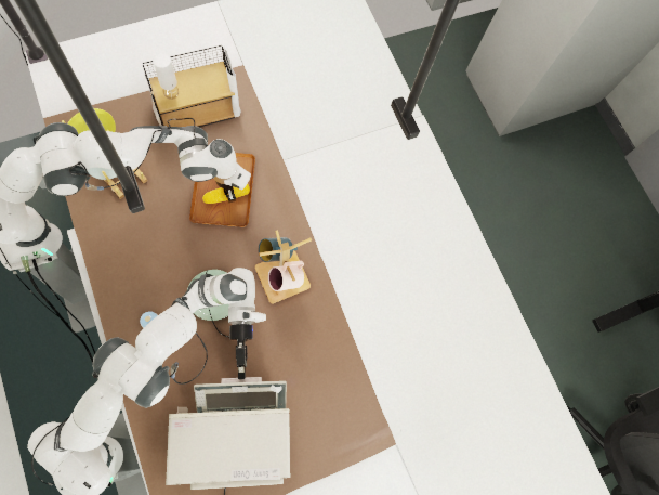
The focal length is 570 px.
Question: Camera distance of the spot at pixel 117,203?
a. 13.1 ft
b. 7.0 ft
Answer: b

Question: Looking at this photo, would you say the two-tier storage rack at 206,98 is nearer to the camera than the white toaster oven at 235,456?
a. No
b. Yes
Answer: a

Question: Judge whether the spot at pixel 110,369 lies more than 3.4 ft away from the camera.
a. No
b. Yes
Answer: b

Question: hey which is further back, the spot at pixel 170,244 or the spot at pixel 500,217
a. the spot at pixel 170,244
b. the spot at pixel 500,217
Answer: b

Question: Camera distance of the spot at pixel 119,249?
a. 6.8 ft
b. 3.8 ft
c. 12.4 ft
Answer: a

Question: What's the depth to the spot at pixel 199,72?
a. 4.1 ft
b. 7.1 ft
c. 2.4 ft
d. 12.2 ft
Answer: b

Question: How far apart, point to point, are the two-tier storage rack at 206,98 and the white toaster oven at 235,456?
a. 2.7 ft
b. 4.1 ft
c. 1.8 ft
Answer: b

